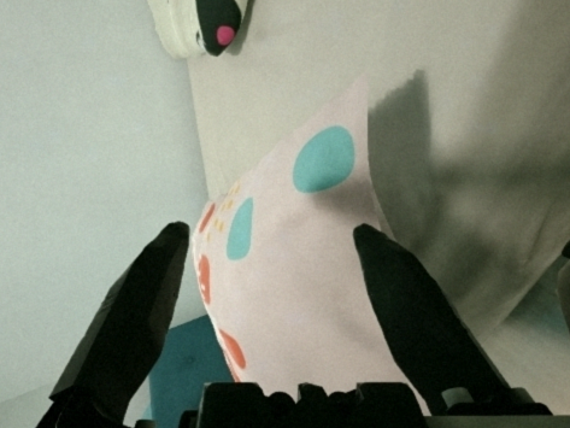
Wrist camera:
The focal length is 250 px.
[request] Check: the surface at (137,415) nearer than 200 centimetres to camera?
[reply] Yes.
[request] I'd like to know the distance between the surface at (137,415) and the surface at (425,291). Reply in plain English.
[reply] The segment joining the surface at (137,415) and the surface at (425,291) has a length of 156.8 centimetres.
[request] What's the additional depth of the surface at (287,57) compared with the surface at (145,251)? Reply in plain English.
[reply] The surface at (287,57) sits deeper in the scene than the surface at (145,251), by 23.3 centimetres.
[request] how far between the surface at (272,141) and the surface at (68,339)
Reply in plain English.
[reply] The Euclidean distance from the surface at (272,141) to the surface at (68,339) measures 143.6 centimetres.
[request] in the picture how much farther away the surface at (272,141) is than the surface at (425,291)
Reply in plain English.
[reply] The extra depth of the surface at (272,141) over the surface at (425,291) is 32.2 centimetres.
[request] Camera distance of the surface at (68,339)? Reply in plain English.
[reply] The photo places the surface at (68,339) at a depth of 107.9 centimetres.
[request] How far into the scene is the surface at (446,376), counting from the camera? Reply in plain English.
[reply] From the look of it, the surface at (446,376) is 7.3 centimetres from the camera.
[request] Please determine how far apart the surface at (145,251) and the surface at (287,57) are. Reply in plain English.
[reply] A string stretched from the surface at (145,251) to the surface at (287,57) would measure 31.4 centimetres.
